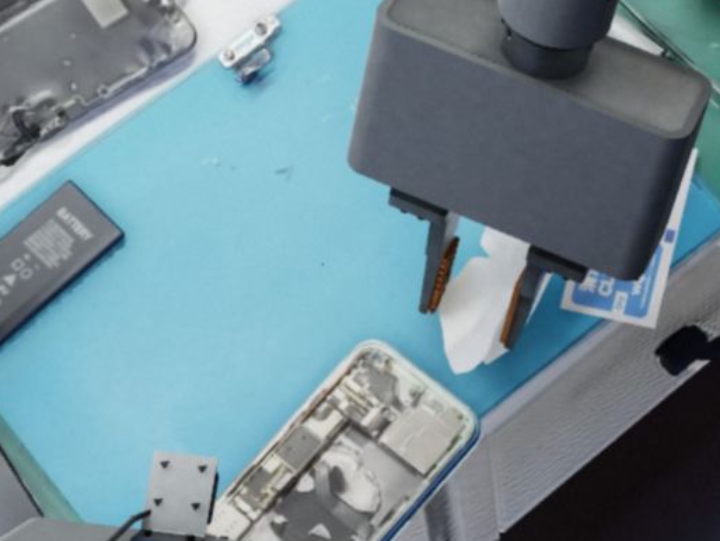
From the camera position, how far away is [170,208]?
47.26 inches

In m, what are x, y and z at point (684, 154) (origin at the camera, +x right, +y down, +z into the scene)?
(0.131, -0.047, 1.008)

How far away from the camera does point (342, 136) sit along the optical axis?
1208 millimetres

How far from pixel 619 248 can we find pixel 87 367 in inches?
10.84

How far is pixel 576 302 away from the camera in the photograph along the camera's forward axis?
116.3 centimetres

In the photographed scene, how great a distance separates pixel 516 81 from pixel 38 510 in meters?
0.31

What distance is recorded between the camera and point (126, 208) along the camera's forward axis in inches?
47.33

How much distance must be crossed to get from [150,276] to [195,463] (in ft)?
0.57

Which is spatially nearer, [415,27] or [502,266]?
[415,27]

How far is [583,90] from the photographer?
1.00 m

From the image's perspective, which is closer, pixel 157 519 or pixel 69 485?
pixel 157 519

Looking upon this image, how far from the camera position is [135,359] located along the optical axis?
3.840 feet

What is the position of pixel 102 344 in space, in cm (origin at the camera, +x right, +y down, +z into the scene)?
(-12.1, 3.5, 117.5)

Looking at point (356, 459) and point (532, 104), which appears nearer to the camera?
point (532, 104)

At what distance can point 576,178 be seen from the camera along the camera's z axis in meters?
1.02

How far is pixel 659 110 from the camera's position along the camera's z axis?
1.00 meters

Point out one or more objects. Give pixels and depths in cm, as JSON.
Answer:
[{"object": "small metal bracket", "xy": [233, 58], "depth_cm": 122.6}]

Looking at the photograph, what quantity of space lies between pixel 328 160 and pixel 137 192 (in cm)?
9.3
